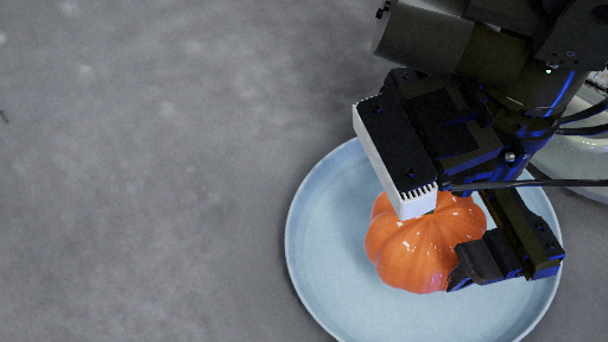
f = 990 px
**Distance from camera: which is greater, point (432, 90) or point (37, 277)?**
Point (37, 277).

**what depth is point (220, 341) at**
27.3 inches.

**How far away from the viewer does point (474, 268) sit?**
22.1 inches.

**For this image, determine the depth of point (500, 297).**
27.8 inches.

